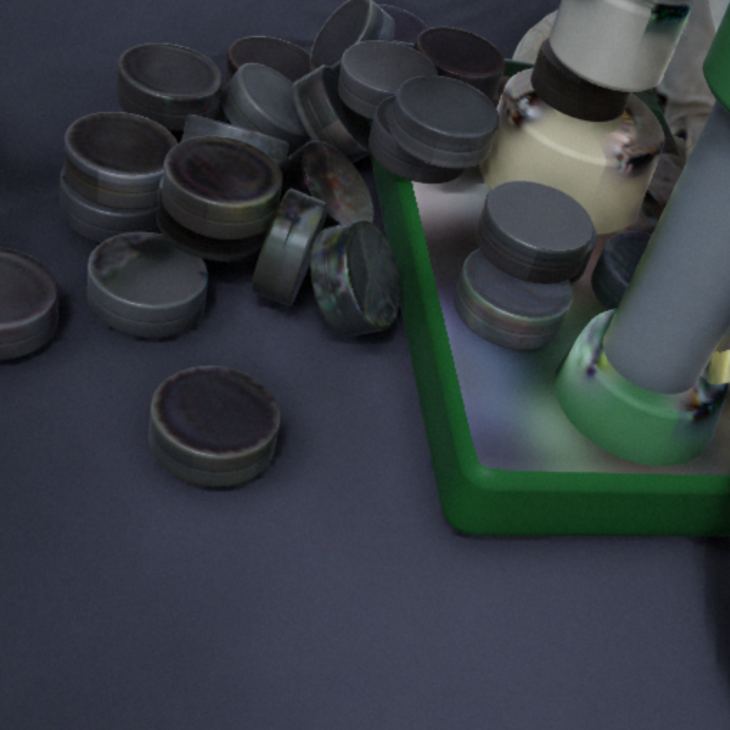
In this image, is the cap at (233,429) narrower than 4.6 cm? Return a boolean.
true
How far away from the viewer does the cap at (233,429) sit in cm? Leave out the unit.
30.0
